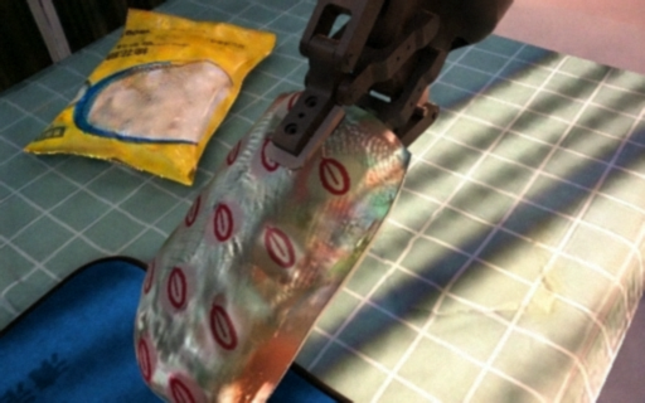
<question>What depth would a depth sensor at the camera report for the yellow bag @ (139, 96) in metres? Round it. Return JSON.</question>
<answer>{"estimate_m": 0.54}</answer>
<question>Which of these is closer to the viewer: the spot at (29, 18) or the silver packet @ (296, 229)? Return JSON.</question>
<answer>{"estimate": "silver packet @ (296, 229)"}</answer>
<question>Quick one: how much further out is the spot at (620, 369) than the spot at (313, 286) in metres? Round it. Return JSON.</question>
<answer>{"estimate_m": 0.84}</answer>
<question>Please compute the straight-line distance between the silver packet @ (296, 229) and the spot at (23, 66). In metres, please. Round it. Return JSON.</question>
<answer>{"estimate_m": 0.85}</answer>
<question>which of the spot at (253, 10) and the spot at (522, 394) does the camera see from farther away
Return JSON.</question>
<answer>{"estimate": "spot at (253, 10)"}</answer>
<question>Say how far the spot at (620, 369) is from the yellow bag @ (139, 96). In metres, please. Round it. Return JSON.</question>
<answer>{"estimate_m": 0.99}</answer>
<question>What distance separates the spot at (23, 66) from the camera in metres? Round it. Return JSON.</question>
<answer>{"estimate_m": 0.93}</answer>
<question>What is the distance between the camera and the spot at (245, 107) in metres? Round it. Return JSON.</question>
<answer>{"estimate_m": 0.60}</answer>
